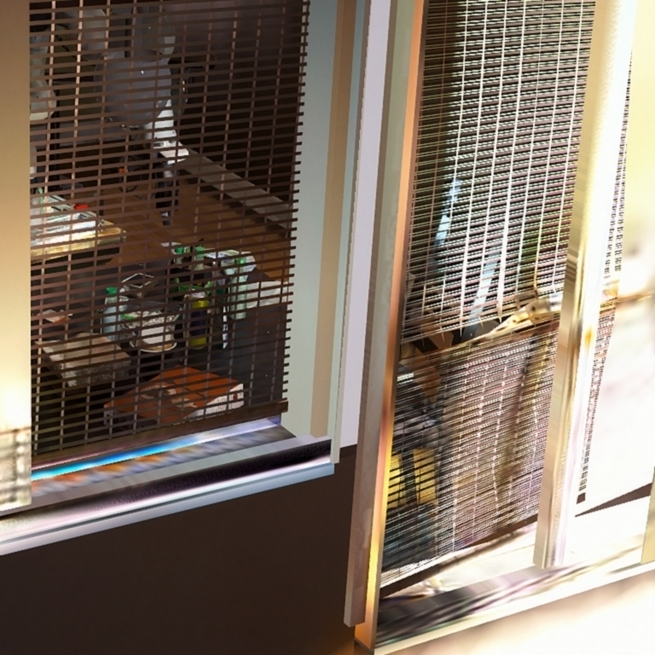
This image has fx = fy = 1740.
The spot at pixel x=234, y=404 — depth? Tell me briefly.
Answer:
4.07 m from the camera.
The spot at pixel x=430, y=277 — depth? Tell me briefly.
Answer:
4.96 m from the camera.
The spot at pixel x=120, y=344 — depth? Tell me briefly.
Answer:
4.38 m from the camera.
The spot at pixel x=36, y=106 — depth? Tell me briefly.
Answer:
4.71 m from the camera.
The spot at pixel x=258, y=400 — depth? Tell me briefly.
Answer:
4.14 m from the camera.
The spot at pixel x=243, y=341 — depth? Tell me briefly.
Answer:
4.45 m from the camera.
